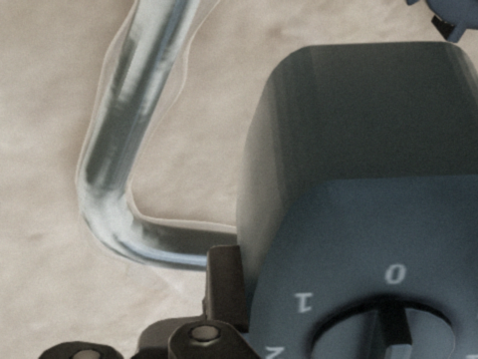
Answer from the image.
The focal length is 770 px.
Camera-to-fan stand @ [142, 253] range? Use millimeters. Format: JSON
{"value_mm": 217}

How far apart sideways are the gripper tips and the fan stand, and in what direction? Use millimeters. Format: JSON Use signs: + is right.
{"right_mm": -52}

